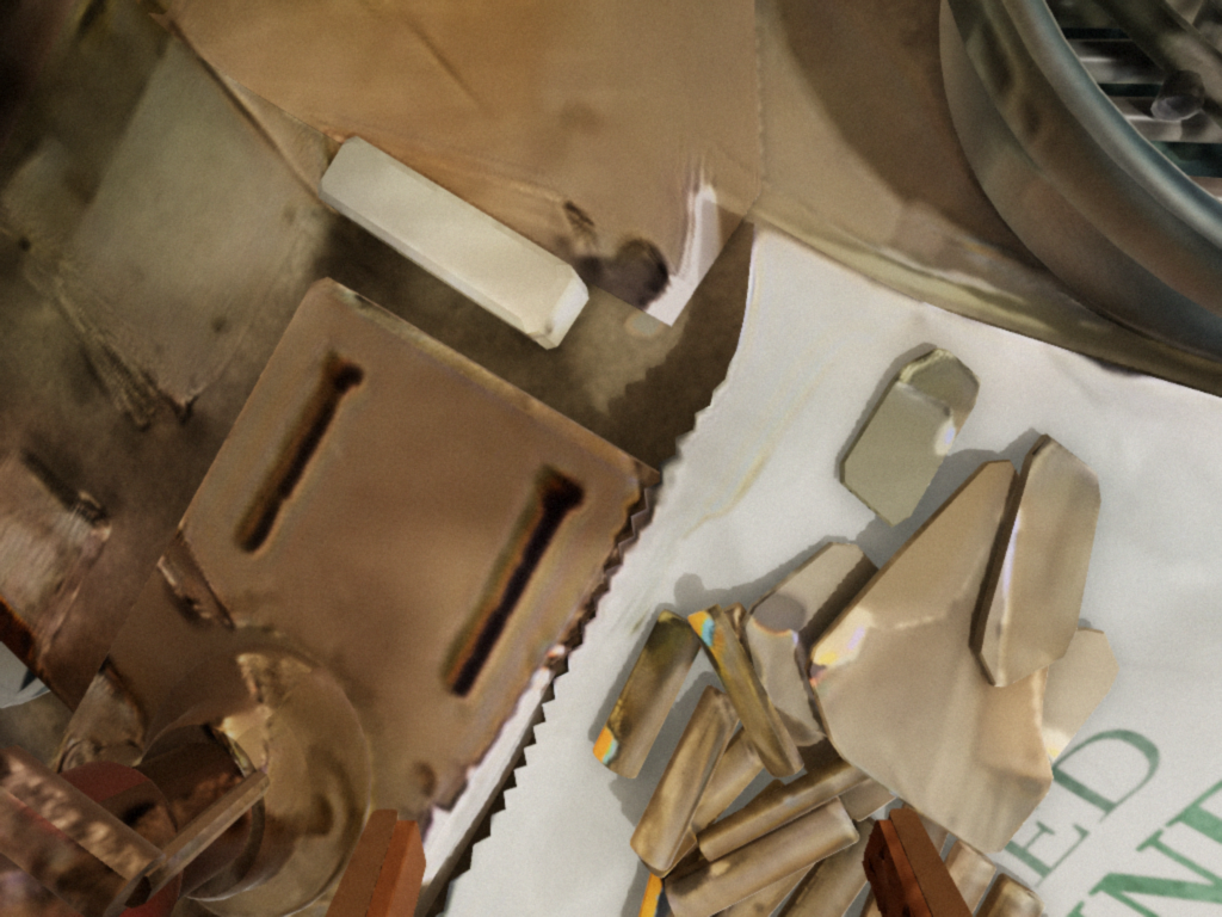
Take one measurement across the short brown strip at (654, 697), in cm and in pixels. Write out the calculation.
Physical size ≈ 2.1 cm
Edges: (625, 683), (671, 706)
Apparent size = sqrt((671 - 625)^2 + (706 - 683)^2) = 51 px
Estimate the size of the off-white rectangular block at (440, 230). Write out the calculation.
Physical size ≈ 14.0 cm
Edges: (333, 160), (575, 318)
Apparent size = sqrt((575 - 333)^2 + (318 - 160)^2) = 289 px
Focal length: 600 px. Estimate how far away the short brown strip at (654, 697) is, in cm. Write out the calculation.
Depth = focal length * physical size / apparent size = 600 * 2.1 / 51 = 24.7 cm
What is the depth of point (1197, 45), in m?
0.208
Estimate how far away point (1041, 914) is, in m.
0.218
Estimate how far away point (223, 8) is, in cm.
35.3
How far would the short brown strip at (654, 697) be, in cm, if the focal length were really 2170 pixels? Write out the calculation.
Depth = focal length * physical size / apparent size = 2170 * 2.1 / 51 = 89.4 cm
